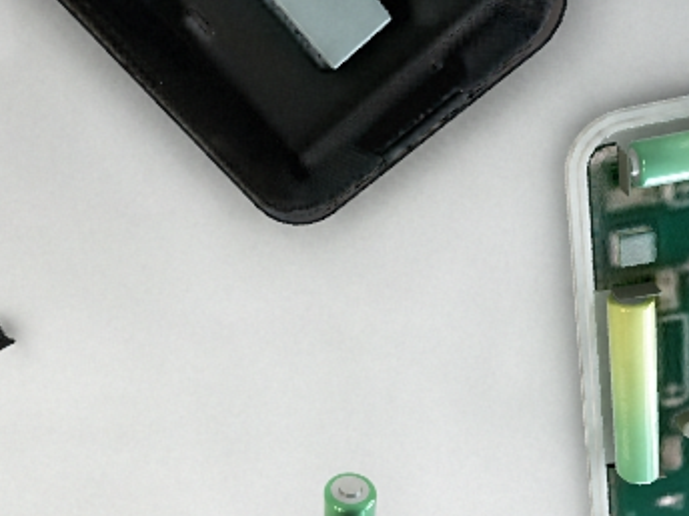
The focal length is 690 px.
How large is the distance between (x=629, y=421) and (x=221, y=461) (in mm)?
84

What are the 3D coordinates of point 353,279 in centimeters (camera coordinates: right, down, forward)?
(0.1, 0.4, 13.1)

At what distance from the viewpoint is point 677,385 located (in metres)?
0.137

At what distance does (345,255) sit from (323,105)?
2.9 cm

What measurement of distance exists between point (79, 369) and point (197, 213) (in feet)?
0.147

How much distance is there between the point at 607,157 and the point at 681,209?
1.7cm

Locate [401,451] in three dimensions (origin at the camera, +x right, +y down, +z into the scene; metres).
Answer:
(0.012, 0.041, 0.149)

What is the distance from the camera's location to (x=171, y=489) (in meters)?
0.154

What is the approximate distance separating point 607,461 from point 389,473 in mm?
45

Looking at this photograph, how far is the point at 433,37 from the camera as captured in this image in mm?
111

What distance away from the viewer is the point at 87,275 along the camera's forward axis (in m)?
0.131

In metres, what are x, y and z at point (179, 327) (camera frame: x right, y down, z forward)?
(-0.033, 0.014, 0.136)

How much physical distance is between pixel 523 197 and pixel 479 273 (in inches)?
0.65

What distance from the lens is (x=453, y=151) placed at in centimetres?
12.1

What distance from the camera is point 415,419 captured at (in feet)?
0.476

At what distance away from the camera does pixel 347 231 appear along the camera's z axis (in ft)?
0.417

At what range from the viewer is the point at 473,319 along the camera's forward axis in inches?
5.31

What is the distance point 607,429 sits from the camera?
0.471ft
